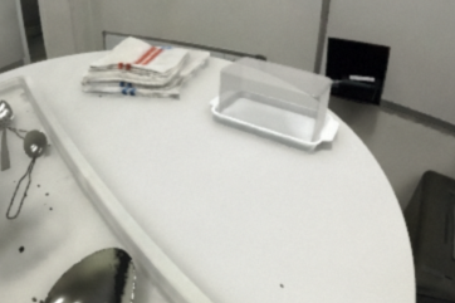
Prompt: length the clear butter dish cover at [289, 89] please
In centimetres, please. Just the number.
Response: 14.4

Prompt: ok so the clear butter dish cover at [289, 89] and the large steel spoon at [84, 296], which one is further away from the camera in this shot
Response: clear butter dish cover

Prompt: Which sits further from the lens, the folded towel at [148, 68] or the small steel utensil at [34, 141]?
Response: folded towel

